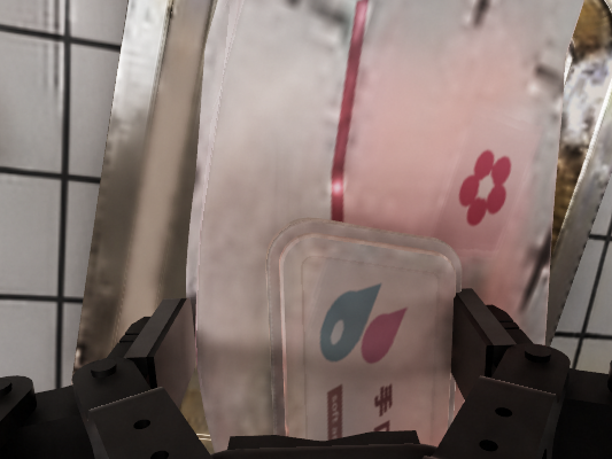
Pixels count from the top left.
<question>How far off is the spot at [611, 13] from whoever took this picture (centimetres)?</question>
<answer>20.2 centimeters, roughly.</answer>
<question>How far away from the viewer does the spot at [284, 341] sit (centimetres)?</question>
<answer>13.6 centimeters from the camera.</answer>
<question>I need to know which of the spot at [596, 424] and the spot at [43, 233] is farther from the camera.</question>
<answer>It's the spot at [43, 233].</answer>
<question>Tell me the distance from the viewpoint to the spot at [176, 380]. Measure in centimetres.</question>
<answer>Its depth is about 13.3 centimeters.</answer>
